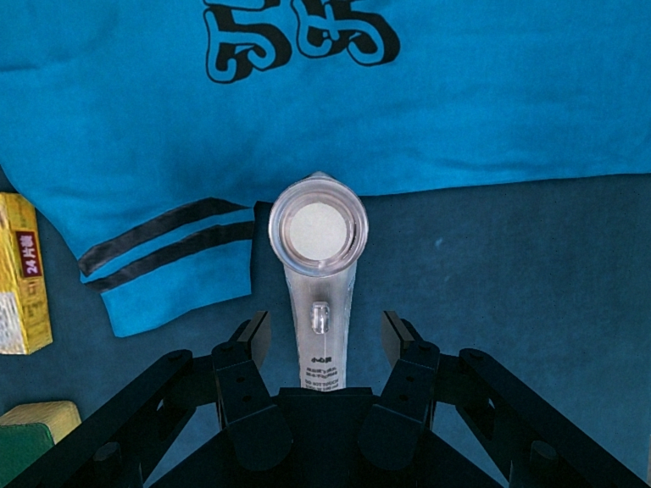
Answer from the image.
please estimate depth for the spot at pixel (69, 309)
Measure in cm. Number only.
24.8
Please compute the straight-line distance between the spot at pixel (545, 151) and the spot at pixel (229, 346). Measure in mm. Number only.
298
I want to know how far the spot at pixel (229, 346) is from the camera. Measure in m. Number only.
0.103
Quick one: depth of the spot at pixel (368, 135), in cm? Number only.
22.1
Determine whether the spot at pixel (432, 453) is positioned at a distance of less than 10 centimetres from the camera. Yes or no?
yes
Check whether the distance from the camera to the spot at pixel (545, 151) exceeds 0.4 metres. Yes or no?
no
